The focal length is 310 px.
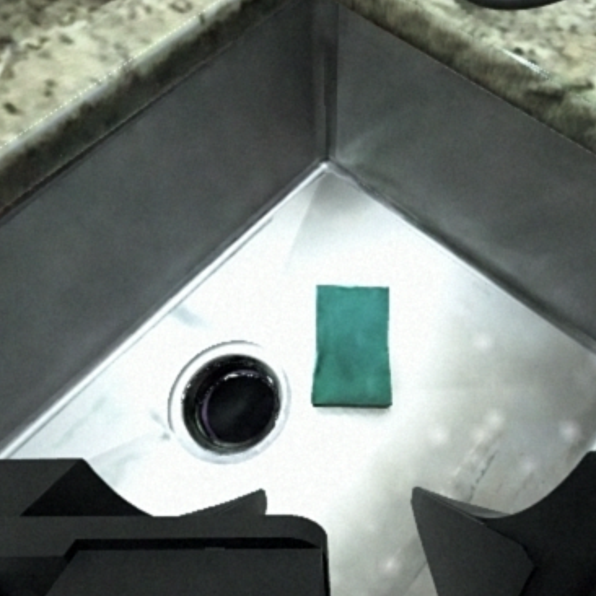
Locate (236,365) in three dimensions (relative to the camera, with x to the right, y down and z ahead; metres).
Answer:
(-0.056, 0.081, 0.318)

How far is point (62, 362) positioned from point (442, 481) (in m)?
0.331

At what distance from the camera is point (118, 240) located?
26.3 cm

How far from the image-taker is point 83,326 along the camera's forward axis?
27.4 centimetres

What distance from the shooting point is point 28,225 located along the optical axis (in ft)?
0.718

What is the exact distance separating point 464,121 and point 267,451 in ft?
0.987

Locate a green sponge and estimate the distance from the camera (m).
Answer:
(354,367), 0.252 m

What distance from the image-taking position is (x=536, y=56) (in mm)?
203

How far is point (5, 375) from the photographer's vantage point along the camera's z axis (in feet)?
0.808

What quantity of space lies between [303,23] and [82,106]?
0.173 m

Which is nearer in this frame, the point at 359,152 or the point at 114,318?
the point at 114,318

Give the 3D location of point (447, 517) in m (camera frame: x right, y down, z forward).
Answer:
(0.052, 0.076, 0.083)

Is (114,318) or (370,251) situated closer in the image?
(114,318)

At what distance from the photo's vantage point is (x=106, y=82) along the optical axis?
0.731 ft

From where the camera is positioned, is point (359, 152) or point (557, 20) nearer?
point (557, 20)

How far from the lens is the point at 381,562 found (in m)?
0.190

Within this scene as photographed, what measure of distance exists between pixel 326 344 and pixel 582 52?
237mm

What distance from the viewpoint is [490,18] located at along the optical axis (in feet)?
0.725
